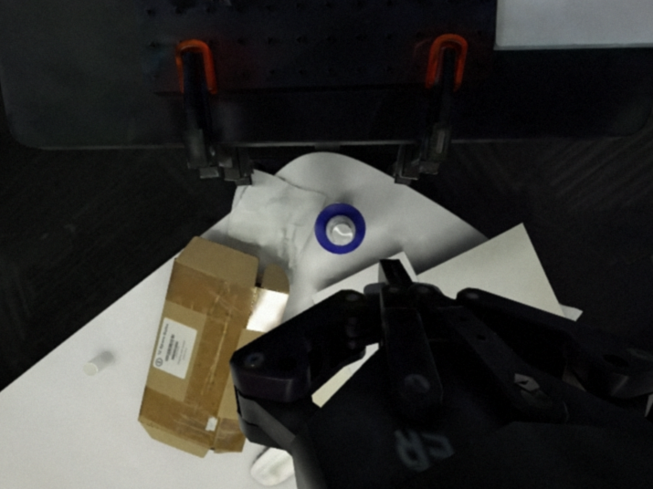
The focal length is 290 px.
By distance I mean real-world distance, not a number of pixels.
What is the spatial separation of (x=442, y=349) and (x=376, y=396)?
0.030 meters

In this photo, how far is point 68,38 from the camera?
0.894ft

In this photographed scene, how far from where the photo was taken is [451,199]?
44.20 inches

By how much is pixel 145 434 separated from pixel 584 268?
1.510m

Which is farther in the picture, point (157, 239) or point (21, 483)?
point (157, 239)

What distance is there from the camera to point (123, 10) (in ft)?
0.877

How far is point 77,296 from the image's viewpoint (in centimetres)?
120.4

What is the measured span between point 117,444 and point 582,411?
648 mm

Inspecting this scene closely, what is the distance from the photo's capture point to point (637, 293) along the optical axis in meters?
1.160

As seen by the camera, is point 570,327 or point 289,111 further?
point 289,111

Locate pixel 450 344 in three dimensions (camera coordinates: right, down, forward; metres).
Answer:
(0.040, 0.032, 0.092)

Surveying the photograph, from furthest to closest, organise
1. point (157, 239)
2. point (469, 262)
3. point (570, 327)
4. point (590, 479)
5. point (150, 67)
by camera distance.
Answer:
1. point (157, 239)
2. point (469, 262)
3. point (150, 67)
4. point (570, 327)
5. point (590, 479)

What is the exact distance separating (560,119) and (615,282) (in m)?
1.336

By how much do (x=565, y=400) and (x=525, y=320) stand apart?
33 millimetres

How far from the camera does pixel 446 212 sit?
0.419 m

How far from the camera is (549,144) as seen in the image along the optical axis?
1.088 meters

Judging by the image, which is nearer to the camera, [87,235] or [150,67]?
[150,67]

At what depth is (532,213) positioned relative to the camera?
1124mm

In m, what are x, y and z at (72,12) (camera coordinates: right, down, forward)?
(-0.225, -0.207, 0.269)

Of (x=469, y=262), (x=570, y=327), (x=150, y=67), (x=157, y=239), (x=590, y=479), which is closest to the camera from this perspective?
(x=590, y=479)

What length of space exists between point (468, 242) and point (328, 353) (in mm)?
384

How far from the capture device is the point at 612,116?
0.263m

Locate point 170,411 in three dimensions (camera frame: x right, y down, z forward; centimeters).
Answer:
(-21.9, 23.6, 41.0)
